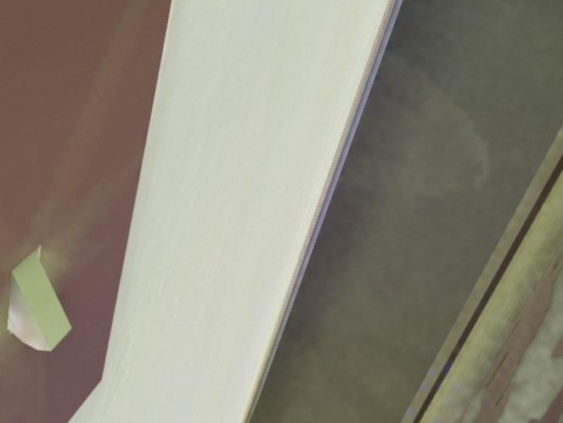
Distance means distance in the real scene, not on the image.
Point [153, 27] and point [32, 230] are 41 mm apart.
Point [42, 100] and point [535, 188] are 369 mm apart.
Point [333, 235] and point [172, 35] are 388 mm apart.
